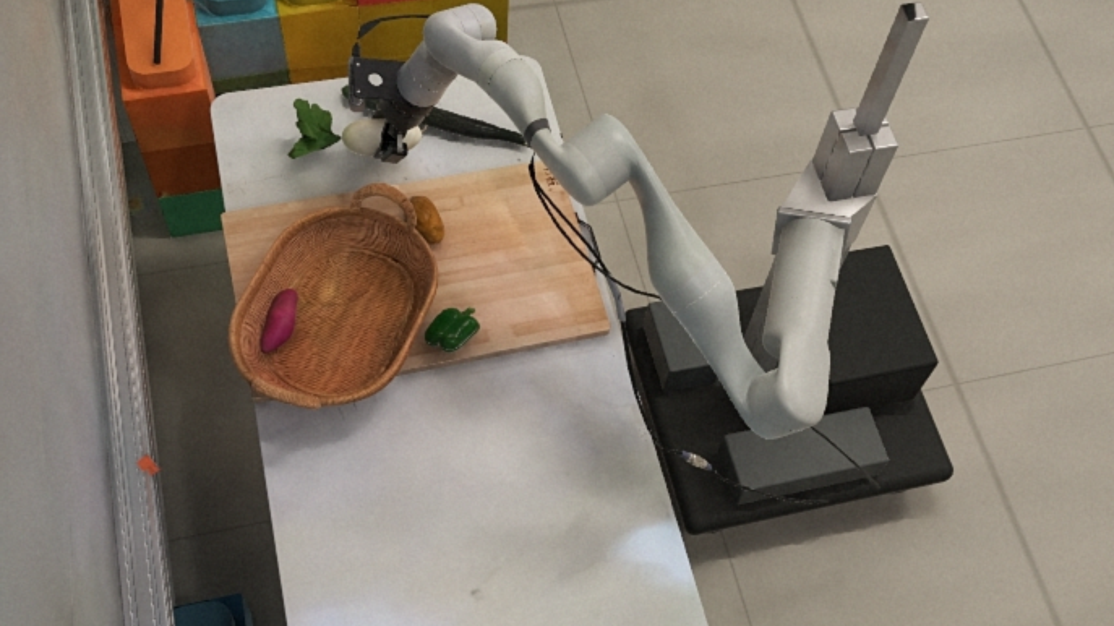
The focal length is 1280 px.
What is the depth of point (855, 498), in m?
2.49
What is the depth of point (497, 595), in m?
1.87
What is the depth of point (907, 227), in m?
2.96
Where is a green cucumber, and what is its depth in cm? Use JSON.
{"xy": [443, 124], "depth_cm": 222.5}
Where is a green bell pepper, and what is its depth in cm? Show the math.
Location: (440, 331)
Edges: (432, 346), (474, 308)
Size in pixels = √((474 − 432)² + (346 − 308)²) = 57 px
Physical size ≈ 9.1 cm
Distance = focal length × physical size ÷ size in pixels = 1280 × 9.1 ÷ 57 = 204.4 cm
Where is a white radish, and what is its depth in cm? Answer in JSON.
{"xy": [370, 135], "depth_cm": 213.5}
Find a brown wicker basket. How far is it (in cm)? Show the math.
Location: (323, 253)
Edges: (266, 253), (413, 343)
Size in pixels = √((413 − 266)² + (343 − 253)²) = 172 px
Physical size ≈ 28.1 cm
Distance = focal length × physical size ÷ size in pixels = 1280 × 28.1 ÷ 172 = 209.1 cm
